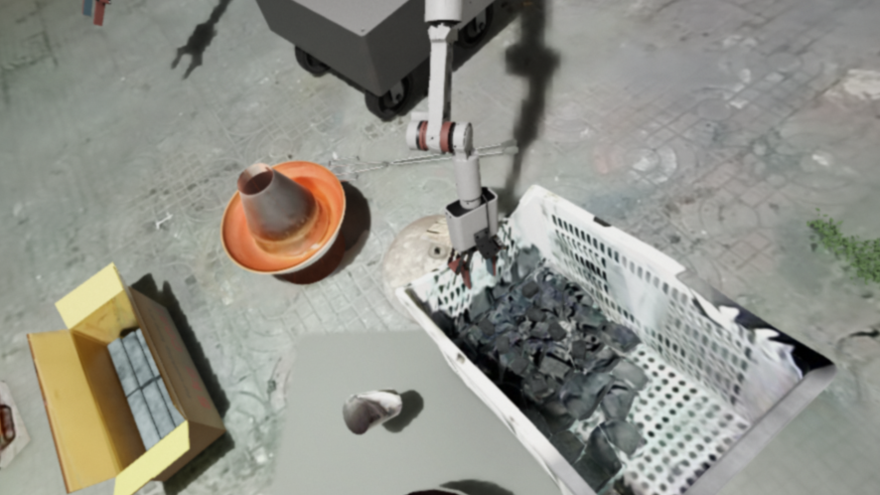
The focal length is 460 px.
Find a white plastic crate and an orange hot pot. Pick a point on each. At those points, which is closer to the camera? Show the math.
White plastic crate: pixel (686, 434), depth ~ 79.6 cm
Orange hot pot: pixel (307, 204), depth ~ 108.6 cm
Depths: 79.6 < 108.6
Closer to the camera: white plastic crate
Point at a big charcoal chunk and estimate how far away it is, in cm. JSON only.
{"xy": [626, 437], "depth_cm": 80.9}
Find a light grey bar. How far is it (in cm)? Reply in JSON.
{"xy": [133, 341], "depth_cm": 122.0}
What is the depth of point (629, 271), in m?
0.79
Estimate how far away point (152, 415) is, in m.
1.10
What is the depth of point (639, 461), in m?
0.80
